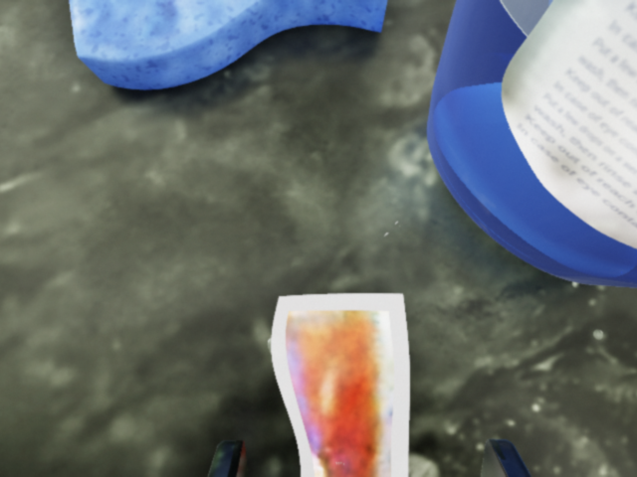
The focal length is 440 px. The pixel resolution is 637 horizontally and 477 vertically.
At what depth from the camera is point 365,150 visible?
16.5 centimetres

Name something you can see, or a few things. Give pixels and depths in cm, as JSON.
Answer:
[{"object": "wrapper", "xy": [353, 415], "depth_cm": 14.2}]

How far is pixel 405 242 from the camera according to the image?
0.16m

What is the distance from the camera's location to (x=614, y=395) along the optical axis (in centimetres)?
14.7

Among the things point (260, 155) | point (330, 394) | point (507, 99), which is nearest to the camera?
point (507, 99)

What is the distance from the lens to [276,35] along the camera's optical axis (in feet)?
0.57

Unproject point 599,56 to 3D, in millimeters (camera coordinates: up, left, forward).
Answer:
(32, -50, 76)

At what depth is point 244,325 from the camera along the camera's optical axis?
154 mm

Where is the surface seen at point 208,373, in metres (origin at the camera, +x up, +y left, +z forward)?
(-0.046, 0.038, 0.151)

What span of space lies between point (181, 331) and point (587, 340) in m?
0.14

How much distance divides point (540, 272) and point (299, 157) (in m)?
0.10

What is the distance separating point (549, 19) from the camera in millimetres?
79

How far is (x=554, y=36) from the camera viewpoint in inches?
3.17

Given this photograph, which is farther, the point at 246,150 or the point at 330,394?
the point at 246,150

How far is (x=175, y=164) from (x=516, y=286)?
132 millimetres

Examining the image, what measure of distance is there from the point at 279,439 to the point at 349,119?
11.8 cm

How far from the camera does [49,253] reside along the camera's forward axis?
0.523 ft
